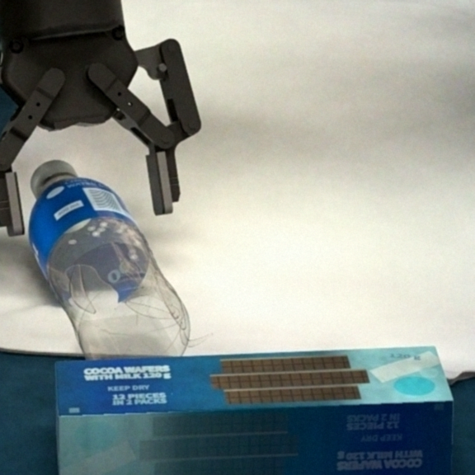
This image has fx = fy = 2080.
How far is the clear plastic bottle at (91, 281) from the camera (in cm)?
124.4
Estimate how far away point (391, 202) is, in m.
1.362
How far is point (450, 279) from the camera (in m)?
1.278
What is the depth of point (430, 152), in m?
1.423
